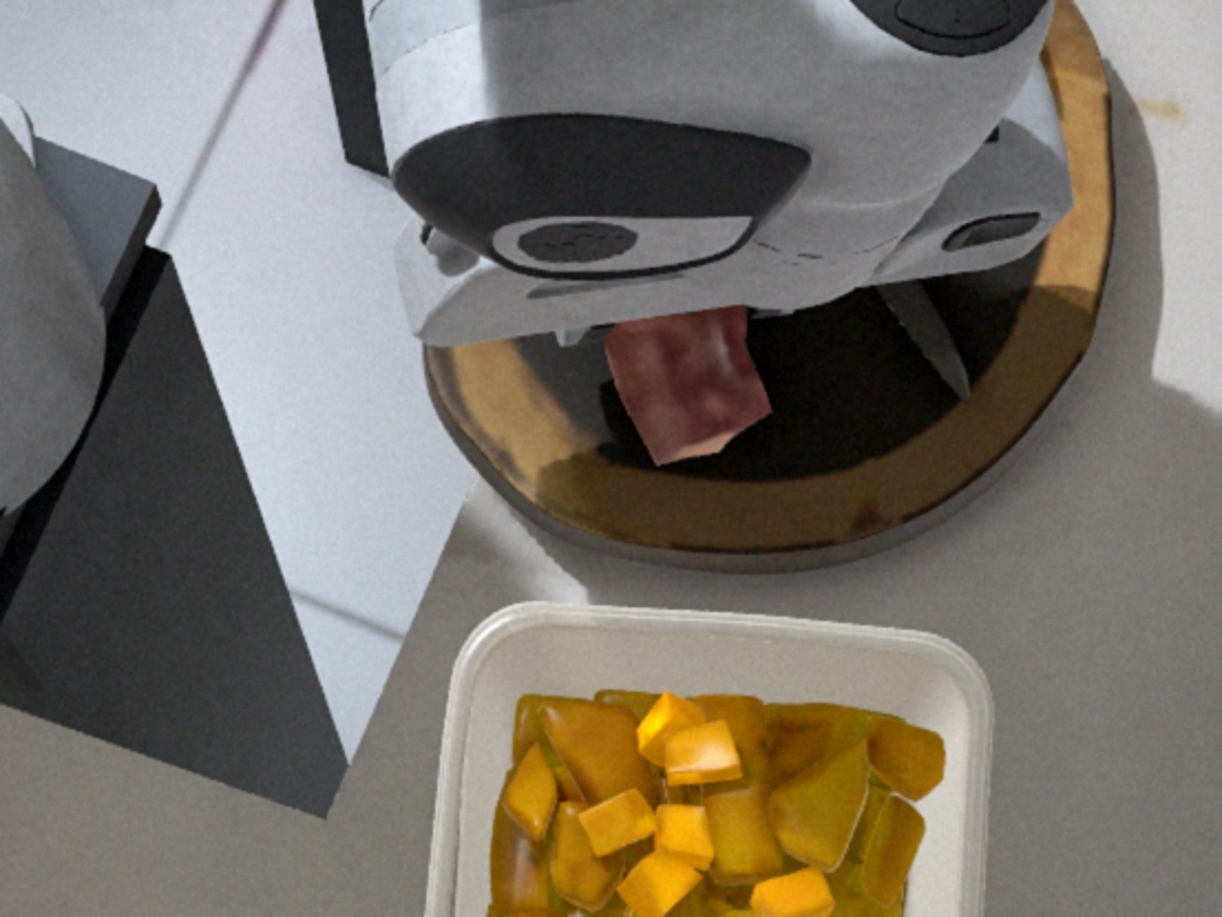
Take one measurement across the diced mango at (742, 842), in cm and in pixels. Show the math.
Real size ≈ 3.3 cm
Edges: (735, 780), (748, 883)
Size in pixels = √((748 - 735)² + (883 - 780)²) = 104 px
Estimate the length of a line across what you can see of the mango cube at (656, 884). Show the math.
Real size ≈ 2.2 cm
Edges: (632, 909), (681, 859)
Size in pixels = √((681 - 632)² + (909 - 859)²) = 70 px
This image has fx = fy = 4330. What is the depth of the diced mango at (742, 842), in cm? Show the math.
Distance = focal length · real size / size in pixels = 4330 · 3.3 / 104 = 137.4 cm
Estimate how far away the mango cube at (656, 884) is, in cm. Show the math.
Distance = focal length · real size / size in pixels = 4330 · 2.2 / 70 = 136.1 cm
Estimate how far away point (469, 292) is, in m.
1.278
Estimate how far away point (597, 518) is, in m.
1.409
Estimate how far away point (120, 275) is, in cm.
146.4
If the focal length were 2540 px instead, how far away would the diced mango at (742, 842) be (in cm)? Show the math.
Distance = focal length · real size / size in pixels = 2540 · 3.3 / 104 = 80.6 cm
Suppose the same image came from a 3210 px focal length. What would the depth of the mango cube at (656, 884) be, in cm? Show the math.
Distance = focal length · real size / size in pixels = 3210 · 2.2 / 70 = 100.9 cm
